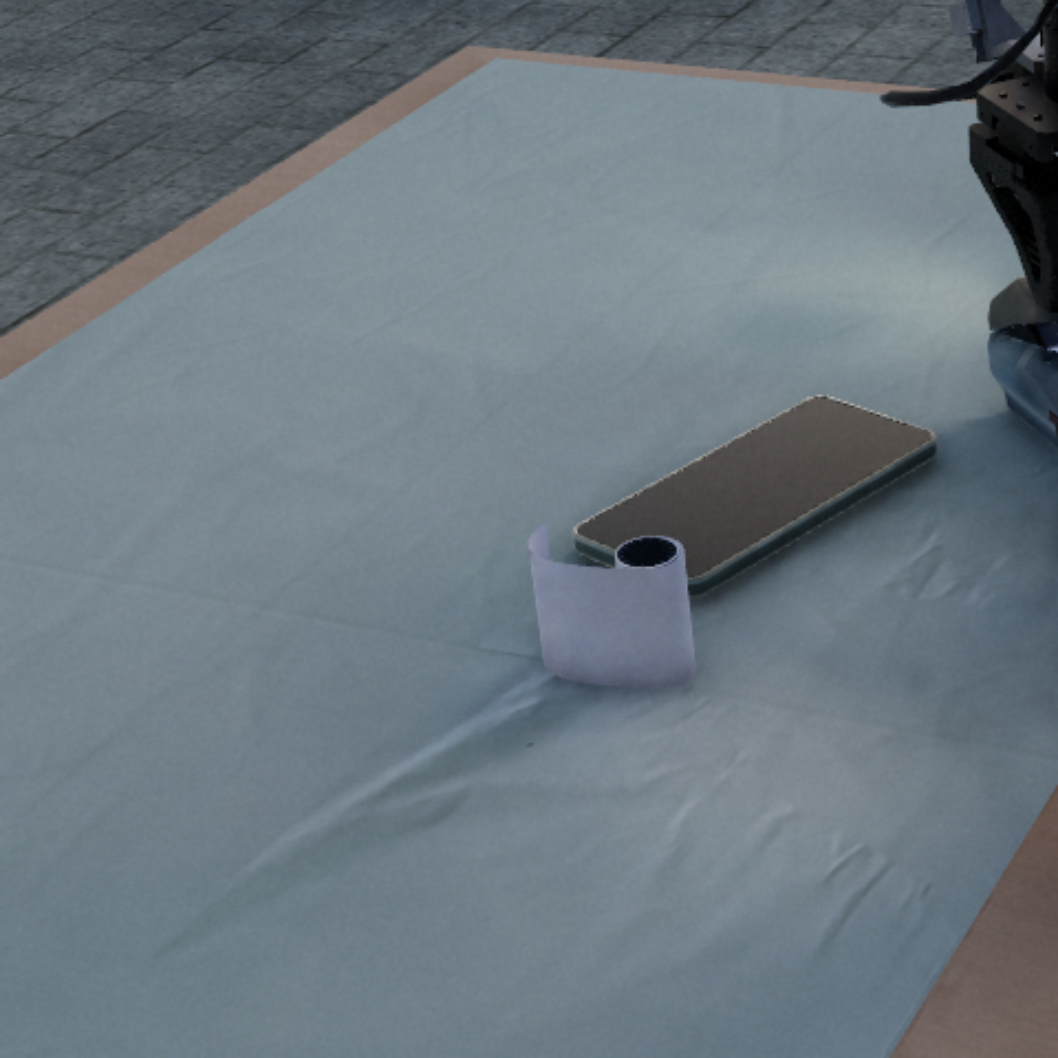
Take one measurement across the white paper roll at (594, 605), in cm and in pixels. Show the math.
Actual span: about 6.3 cm
Edge pixels: (538, 611), (687, 597)
Span in the image = sqrt((687 - 538)^2 + (611 - 597)^2) = 150 px
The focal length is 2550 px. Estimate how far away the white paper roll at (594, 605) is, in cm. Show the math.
Depth = focal length * actual span / span in the image = 2550 * 6.3 / 150 = 107.1 cm
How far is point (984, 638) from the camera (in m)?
1.043
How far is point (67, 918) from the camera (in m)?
0.925
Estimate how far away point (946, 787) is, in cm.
95.3
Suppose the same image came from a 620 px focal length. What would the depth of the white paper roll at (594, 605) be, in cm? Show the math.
Depth = focal length * actual span / span in the image = 620 * 6.3 / 150 = 26.0 cm
